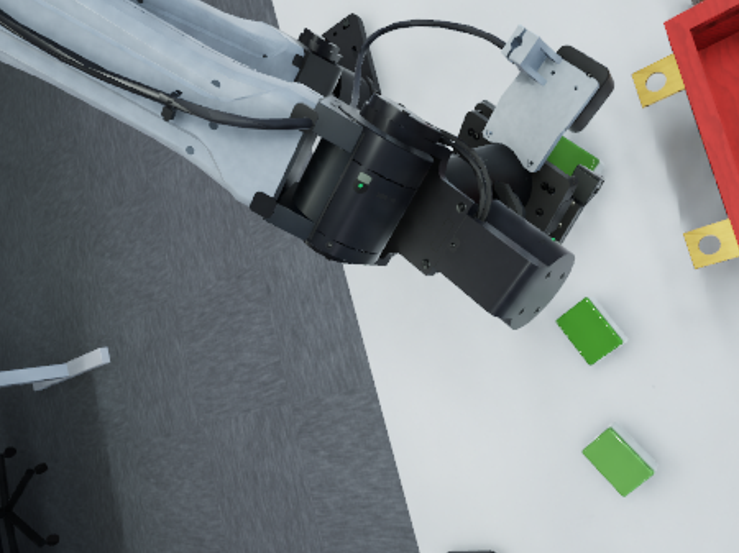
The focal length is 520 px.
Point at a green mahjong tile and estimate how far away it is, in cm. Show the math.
Position in the image: (598, 337)
Edges: (572, 306), (609, 352)
Size in pixels = √((609 − 572)² + (352 − 306)²) = 59 px
True size ≈ 5.1 cm
Depth = focal length × true size ÷ size in pixels = 520 × 5.1 ÷ 59 = 44.9 cm
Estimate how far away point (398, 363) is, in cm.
61.3
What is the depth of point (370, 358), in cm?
63.5
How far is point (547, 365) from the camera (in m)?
0.52
